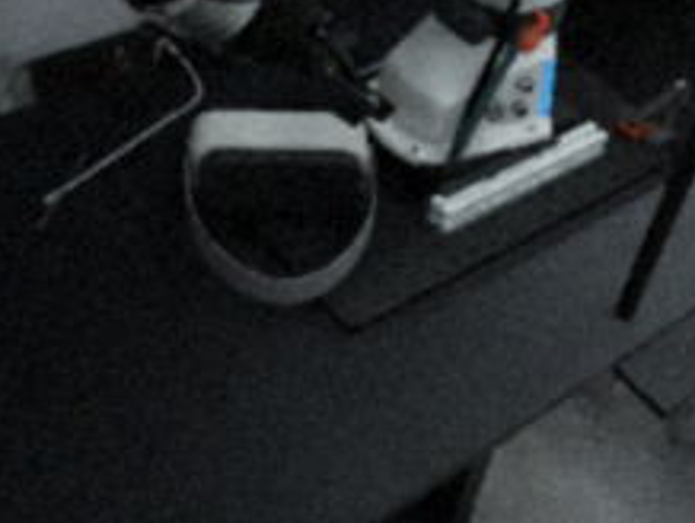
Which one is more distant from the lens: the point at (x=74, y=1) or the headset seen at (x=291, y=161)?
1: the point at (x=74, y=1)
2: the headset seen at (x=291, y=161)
1: the point at (x=74, y=1)

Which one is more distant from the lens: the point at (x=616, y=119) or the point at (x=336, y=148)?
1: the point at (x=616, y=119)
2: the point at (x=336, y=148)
1: the point at (x=616, y=119)

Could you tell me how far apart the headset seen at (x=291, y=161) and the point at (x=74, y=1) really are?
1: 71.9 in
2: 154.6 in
1: 71.9 in

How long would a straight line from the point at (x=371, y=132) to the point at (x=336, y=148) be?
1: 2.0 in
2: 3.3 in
2: 3.3 in

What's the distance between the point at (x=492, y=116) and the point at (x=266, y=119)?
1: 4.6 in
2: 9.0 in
2: 9.0 in

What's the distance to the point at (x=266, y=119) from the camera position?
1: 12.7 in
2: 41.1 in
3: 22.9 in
2: 41.1 in

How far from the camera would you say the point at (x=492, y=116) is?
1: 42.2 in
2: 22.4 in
1: 42.2 in

